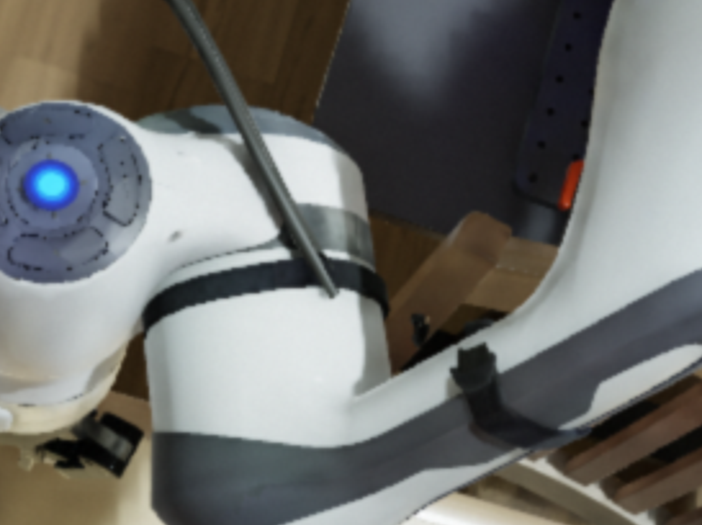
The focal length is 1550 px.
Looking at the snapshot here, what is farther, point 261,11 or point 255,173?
point 261,11

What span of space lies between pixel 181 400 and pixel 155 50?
130.7 centimetres

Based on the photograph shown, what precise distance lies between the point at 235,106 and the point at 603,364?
0.17 meters

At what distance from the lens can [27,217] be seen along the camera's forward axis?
0.53 m

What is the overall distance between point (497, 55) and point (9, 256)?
0.63 meters

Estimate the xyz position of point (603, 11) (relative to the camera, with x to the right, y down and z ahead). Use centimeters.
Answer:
(17.7, -17.7, 111.0)

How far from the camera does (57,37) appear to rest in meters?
1.81

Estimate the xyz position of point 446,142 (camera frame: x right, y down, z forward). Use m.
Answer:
(0.065, -0.082, 1.074)

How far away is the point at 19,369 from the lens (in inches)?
23.12

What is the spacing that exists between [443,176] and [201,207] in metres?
0.52

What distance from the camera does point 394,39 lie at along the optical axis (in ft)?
3.56

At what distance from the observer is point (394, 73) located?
42.46 inches

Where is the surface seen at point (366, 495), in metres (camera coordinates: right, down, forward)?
(0.005, 0.082, 0.547)

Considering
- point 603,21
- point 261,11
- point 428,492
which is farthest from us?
point 261,11

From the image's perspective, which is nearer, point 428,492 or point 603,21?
point 428,492

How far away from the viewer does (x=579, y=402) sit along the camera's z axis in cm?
51.4

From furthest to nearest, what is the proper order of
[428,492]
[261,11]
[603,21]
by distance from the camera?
[261,11] → [603,21] → [428,492]

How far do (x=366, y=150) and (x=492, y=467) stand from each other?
1.737 feet

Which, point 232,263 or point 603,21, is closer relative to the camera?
point 232,263

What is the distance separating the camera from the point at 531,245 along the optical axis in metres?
0.92

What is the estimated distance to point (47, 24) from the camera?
1.81 meters

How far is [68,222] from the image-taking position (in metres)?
0.53

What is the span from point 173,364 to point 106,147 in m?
0.09
